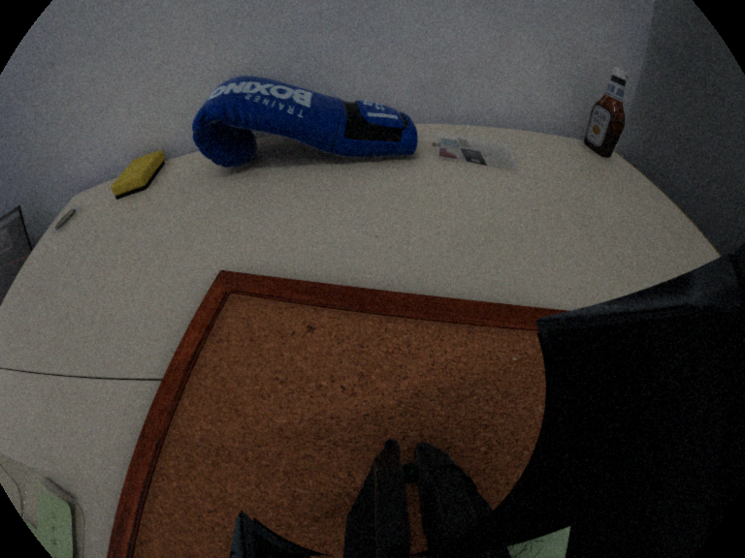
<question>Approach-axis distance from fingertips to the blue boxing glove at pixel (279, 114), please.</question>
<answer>0.204 metres.</answer>
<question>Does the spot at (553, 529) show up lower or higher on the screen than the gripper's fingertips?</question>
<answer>Lower.</answer>
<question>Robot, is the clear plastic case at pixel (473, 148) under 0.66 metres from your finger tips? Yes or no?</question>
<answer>Yes.</answer>
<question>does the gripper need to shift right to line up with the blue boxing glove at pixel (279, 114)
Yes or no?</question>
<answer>No.</answer>
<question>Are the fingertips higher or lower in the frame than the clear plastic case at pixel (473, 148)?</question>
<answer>Lower.</answer>
